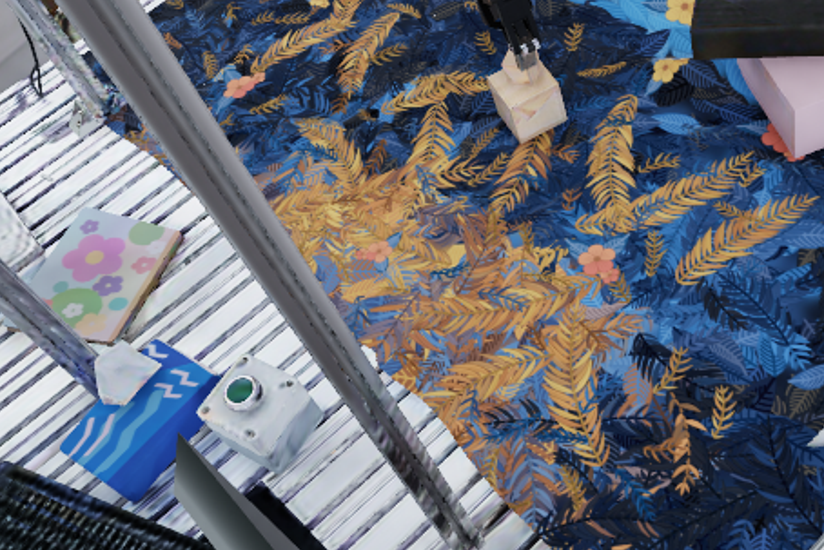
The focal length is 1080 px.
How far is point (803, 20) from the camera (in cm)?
106.6
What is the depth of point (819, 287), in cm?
101.7
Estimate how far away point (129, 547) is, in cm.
96.4
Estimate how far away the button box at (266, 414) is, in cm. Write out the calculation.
Actual span ≈ 9.8 cm
Endpoints: (220, 381), (304, 443)
Span in the image = √((304 − 220)² + (443 − 381)²) = 104 px
Distance = focal length × actual span ÷ span in the image = 1080 × 9.8 ÷ 104 = 101.8 cm
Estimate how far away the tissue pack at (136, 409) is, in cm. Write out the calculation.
Actual span ≈ 13.9 cm
Endpoints: (91, 473), (180, 350)
Span in the image = √((180 − 91)² + (473 − 350)²) = 152 px
Distance = focal length × actual span ÷ span in the image = 1080 × 13.9 ÷ 152 = 98.8 cm
